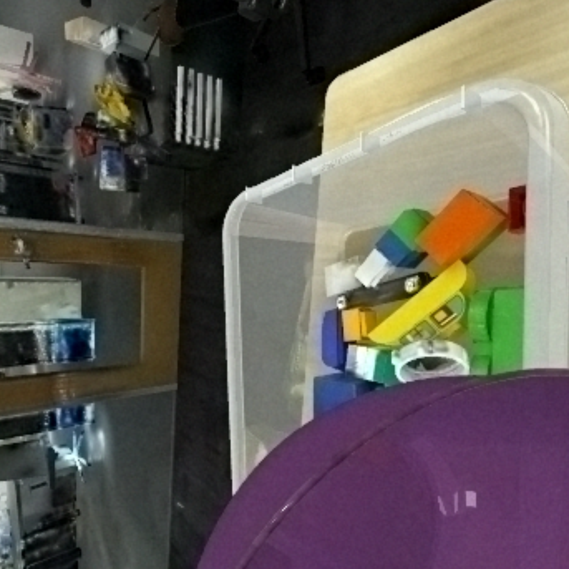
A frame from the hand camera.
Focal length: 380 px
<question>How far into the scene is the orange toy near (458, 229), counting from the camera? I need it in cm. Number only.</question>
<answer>33.7</answer>
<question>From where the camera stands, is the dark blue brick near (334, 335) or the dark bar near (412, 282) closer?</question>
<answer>dark bar</answer>
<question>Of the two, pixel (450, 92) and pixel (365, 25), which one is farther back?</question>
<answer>pixel (365, 25)</answer>
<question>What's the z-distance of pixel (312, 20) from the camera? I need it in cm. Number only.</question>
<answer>170.3</answer>
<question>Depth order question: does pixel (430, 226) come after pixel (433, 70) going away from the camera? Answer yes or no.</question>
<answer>no</answer>
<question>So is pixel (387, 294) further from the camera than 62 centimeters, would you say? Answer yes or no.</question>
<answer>no</answer>
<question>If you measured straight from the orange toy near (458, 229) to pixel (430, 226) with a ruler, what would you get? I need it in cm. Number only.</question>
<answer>2.2</answer>
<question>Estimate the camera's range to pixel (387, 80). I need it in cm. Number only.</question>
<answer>44.5</answer>
